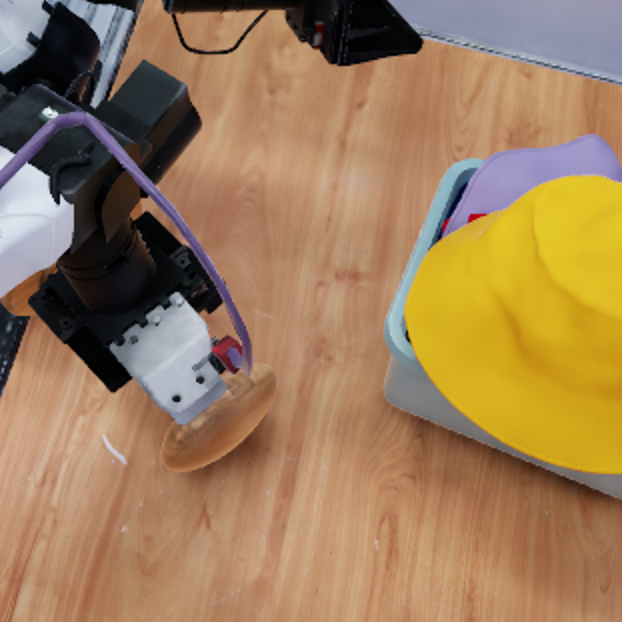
Query: Check if the point at 597,537 is closer to camera than the yellow hat located at 589,333. Reply YES or NO.
Result: NO.
Query: Is it the point at 473,603 or the point at 583,113 that's closer to the camera?
Result: The point at 473,603.
Query: Find the distance between the point at 295,221 and the camera.
Result: Around 1.08 m.
Query: I need the depth offset of the point at 565,53 relative to the point at 535,305, please.
Result: Around 0.52 m.
Query: What's the spatial distance between the yellow hat located at 589,333 and the point at 295,221?
Result: Around 0.39 m.
Query: How far away from the viewer does the point at 435,457 sit?
Result: Around 0.99 m.
Query: Between the point at 435,457 and the point at 565,53, what's the distance?
Result: Around 0.58 m.
Query: Estimate the true distance between the point at 597,537 and the point at 583,113.
Result: Around 0.47 m.
